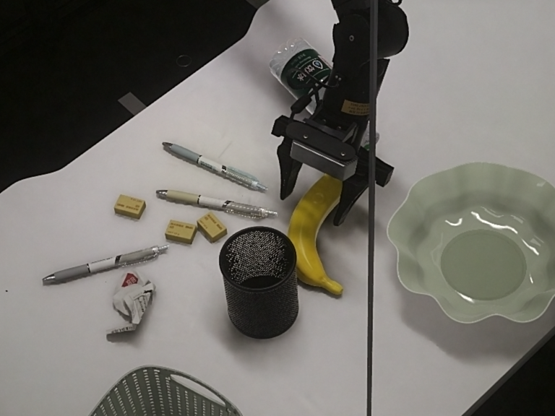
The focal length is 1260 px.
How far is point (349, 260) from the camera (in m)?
1.458
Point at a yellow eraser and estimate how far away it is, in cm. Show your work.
Location: (209, 222)
Endpoints: (202, 216), (221, 238)
Apparent size = √((221 − 202)² + (238 − 216)²) = 29 px
Physical size ≈ 3.4 cm
Distance from the camera = focal length × physical size / apparent size = 1260 × 3.4 / 29 = 147.7 cm
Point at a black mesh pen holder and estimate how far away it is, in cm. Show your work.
Location: (251, 308)
Endpoints: (256, 226), (261, 339)
Apparent size = √((261 − 256)² + (339 − 226)²) = 113 px
Physical size ≈ 13.0 cm
Distance from the camera = focal length × physical size / apparent size = 1260 × 13.0 / 113 = 145.0 cm
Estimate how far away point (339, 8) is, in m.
1.343
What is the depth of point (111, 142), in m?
1.579
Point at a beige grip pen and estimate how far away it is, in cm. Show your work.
Location: (219, 202)
Endpoints: (156, 193), (276, 215)
Apparent size = √((276 − 156)² + (215 − 193)²) = 122 px
Physical size ≈ 14.9 cm
Distance from the camera = focal length × physical size / apparent size = 1260 × 14.9 / 122 = 153.9 cm
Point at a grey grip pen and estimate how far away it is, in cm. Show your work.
Location: (65, 275)
Endpoints: (42, 282), (169, 248)
Apparent size = √((169 − 42)² + (282 − 248)²) = 131 px
Physical size ≈ 15.1 cm
Distance from the camera = focal length × physical size / apparent size = 1260 × 15.1 / 131 = 145.2 cm
